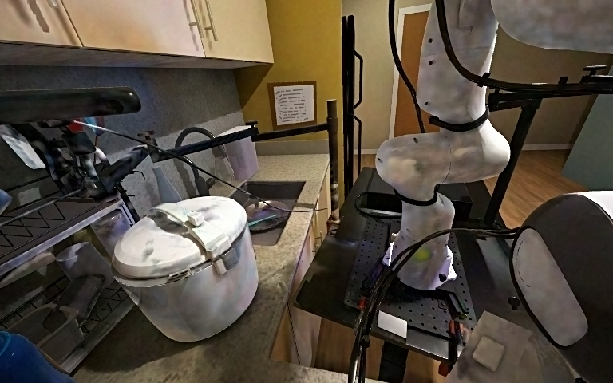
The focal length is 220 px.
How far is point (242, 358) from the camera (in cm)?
45.1
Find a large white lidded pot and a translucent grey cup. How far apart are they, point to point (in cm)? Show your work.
Large white lidded pot: pixel (210, 282), depth ≈ 42.1 cm
Translucent grey cup: pixel (79, 257), depth ≈ 54.0 cm
Difference across the image ≈ 37.4 cm
Depth difference = 54.0 - 42.1 = 11.9 cm
Distance = sqrt(difference across the image^2 + depth difference^2) = sqrt(37.4^2 + 11.9^2) = 39.2 cm
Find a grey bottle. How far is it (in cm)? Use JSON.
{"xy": [171, 194], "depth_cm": 84.1}
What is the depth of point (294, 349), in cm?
72.3
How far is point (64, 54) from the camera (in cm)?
46.0
